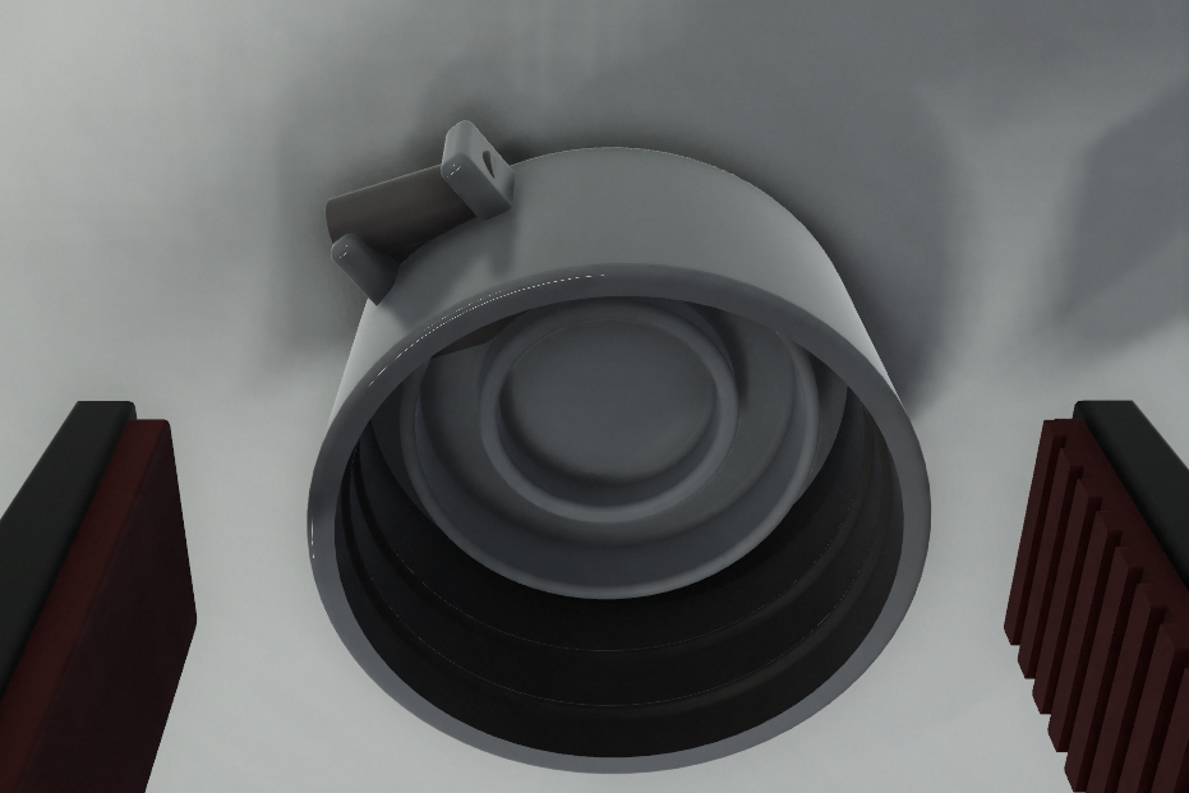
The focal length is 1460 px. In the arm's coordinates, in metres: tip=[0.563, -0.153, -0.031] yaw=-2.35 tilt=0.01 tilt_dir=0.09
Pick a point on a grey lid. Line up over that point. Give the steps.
Grey lid: pixel (609, 544)
Spot straight below the gripper: (592, 350)
Gap right in the picture ≈ 0.003 m
Gap up in the picture ≈ -0.024 m
Picture right, in the arm's axes = (cos(yaw), sin(yaw)) = (cos(-2.35), sin(-2.35)) = (-0.703, -0.711)
Picture up, in the arm's axes = (-sin(yaw), cos(yaw)) = (0.711, -0.703)
Move = gap right × picture right + gap up × picture up = 0.003 × (-0.703, -0.711) + (-0.024) × (0.711, -0.703) = (-0.019, 0.015) m
Target = tip + move = (0.563, -0.153) + (-0.019, 0.015) = (0.544, -0.138) m
Distance to move = √((-0.019)² + 0.015²) = 0.024 m
Lined up before moving (within 0.02 m)? 0.024 ≥ 0.02, so no
